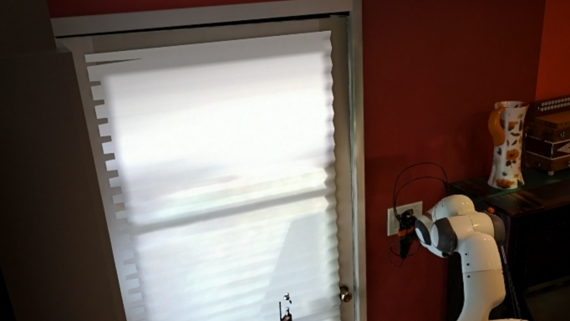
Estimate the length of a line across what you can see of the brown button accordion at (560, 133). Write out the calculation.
True size ≈ 34.3 cm
Edge pixels: (558, 170), (563, 95)
Apparent size = √((563 − 558)² + (170 − 95)²) = 75 px
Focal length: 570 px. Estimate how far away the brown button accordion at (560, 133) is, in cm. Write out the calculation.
Distance = focal length × true size ÷ apparent size = 570 × 34.3 ÷ 75 = 260.7 cm
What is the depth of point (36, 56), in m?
0.744
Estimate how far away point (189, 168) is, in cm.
199.4
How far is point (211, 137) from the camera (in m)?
1.993
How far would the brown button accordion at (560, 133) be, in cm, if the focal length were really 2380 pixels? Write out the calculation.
Distance = focal length × true size ÷ apparent size = 2380 × 34.3 ÷ 75 = 1088.5 cm
